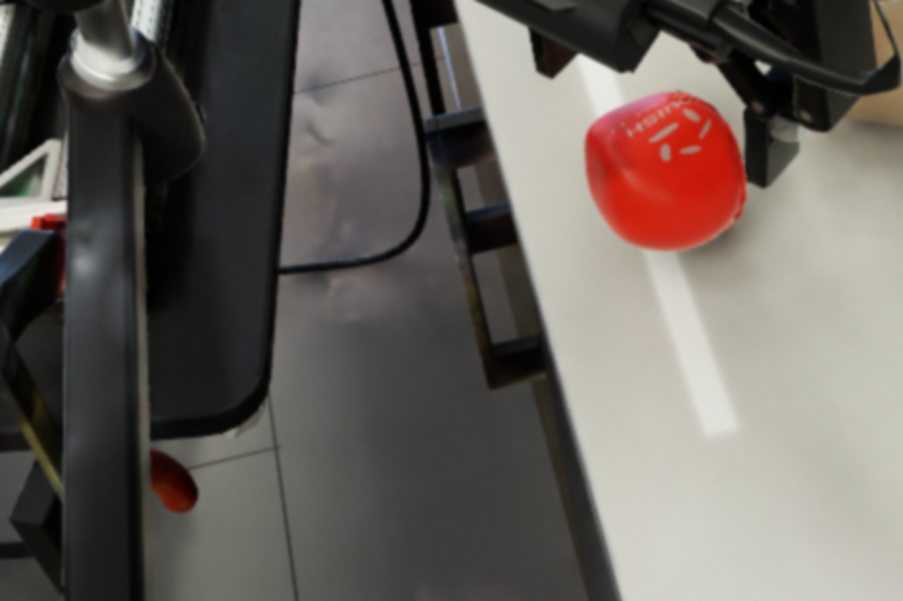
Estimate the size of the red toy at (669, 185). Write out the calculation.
True size ≈ 5.6 cm
Edges: (640, 98), (690, 247)
Apparent size = √((690 − 640)² + (247 − 98)²) = 157 px
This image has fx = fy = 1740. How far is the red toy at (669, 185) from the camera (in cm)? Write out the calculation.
Distance from the camera = focal length × true size / apparent size = 1740 × 5.6 / 157 = 62.1 cm
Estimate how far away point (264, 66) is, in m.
0.867
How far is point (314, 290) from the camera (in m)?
1.753
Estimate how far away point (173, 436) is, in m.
0.739
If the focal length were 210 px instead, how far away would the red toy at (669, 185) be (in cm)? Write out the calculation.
Distance from the camera = focal length × true size / apparent size = 210 × 5.6 / 157 = 7.5 cm
